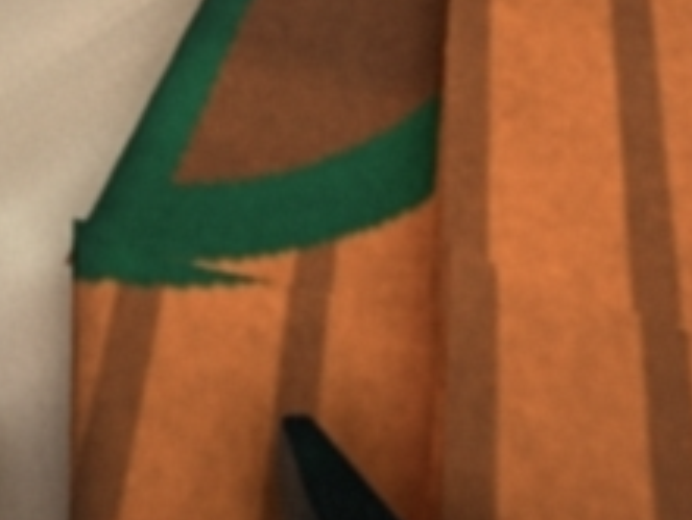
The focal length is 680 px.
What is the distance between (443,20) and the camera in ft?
0.431

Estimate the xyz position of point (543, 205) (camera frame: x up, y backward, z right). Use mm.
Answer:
(10, -117, 27)

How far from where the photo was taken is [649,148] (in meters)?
0.123

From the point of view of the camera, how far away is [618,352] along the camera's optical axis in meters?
0.114

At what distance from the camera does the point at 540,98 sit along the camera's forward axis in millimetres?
122

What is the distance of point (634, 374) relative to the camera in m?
0.114

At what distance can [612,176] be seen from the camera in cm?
12.1

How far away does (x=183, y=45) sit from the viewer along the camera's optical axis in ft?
0.382

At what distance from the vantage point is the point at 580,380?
0.368ft

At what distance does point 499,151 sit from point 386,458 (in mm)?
50

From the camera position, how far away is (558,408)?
4.34 inches

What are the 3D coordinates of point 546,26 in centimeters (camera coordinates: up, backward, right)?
(4.1, -12.5, 3.2)

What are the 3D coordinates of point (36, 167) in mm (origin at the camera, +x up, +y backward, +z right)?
(16, -110, -55)

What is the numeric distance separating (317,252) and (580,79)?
5.2 centimetres
